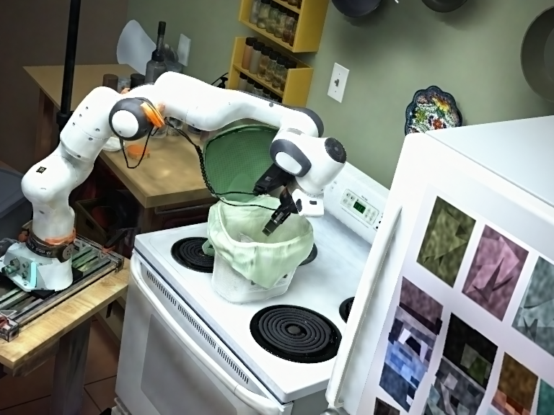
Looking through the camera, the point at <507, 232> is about 124cm away.
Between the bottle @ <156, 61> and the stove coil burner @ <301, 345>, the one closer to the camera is the stove coil burner.
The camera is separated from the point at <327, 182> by 200cm.
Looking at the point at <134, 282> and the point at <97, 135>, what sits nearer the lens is the point at <97, 135>.
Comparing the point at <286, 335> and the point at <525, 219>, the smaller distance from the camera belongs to the point at <525, 219>.
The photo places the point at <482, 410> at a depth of 132cm.
